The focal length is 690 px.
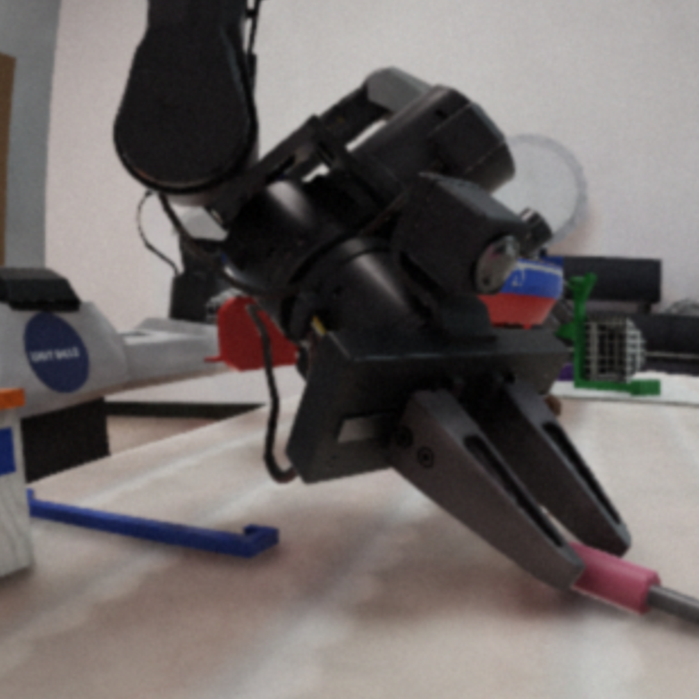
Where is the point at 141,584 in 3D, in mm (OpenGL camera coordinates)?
(-70, -76, -215)

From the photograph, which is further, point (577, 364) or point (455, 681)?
point (577, 364)

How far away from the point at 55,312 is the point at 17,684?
19.10 inches

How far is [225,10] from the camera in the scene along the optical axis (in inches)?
10.58

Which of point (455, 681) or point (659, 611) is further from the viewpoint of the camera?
point (659, 611)

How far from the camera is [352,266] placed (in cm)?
25.9

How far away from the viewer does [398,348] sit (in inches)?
8.32

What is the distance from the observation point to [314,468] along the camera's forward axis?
216mm

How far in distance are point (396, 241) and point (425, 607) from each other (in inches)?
4.88

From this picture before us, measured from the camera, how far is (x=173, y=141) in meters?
0.263

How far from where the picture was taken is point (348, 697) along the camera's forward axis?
0.143 meters

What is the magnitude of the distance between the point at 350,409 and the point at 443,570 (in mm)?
66

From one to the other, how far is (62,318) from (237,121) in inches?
15.27

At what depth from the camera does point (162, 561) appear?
23.7cm

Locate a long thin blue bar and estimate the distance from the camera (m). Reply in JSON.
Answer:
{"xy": [110, 523], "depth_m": 0.266}

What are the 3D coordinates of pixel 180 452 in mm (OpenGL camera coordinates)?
(-111, -65, -442)

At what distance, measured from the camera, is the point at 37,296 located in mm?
560

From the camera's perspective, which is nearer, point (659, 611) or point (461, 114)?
point (659, 611)
